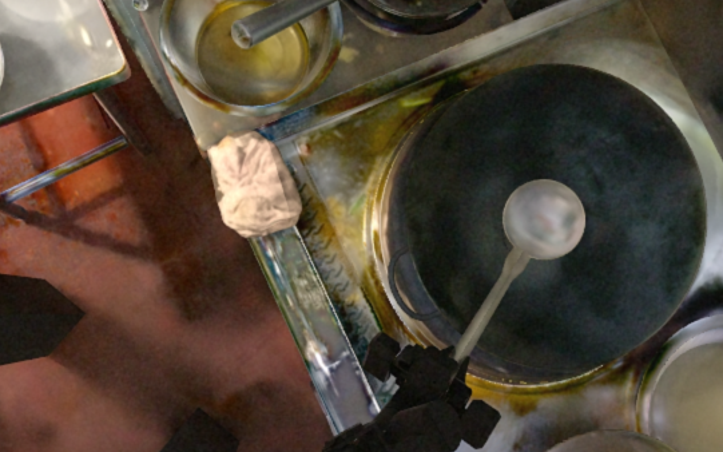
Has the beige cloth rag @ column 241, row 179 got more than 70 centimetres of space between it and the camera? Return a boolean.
True

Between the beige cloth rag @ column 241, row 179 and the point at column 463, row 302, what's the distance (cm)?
38.9 centimetres.

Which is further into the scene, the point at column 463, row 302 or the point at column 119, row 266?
The point at column 119, row 266.

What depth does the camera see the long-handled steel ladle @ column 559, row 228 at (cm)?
107.6 centimetres.

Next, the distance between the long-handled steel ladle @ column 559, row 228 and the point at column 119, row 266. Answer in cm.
123.8 centimetres.

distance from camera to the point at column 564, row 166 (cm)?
113.8 centimetres.

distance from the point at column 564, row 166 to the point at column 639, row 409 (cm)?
40.3 centimetres.

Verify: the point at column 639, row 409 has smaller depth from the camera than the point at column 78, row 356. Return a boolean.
True

